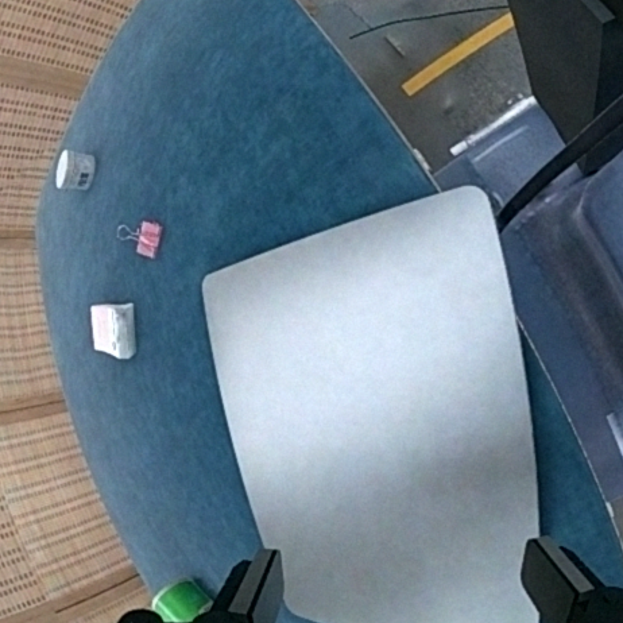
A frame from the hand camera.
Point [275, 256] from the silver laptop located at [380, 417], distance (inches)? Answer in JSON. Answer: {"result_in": 4.5}
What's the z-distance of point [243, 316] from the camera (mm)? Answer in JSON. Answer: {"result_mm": 256}
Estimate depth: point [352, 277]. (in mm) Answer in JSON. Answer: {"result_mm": 203}
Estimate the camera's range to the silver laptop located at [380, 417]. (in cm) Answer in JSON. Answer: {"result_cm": 19.8}
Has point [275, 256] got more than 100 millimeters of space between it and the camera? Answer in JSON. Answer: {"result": true}
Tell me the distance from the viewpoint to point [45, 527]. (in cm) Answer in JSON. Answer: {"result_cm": 67.4}
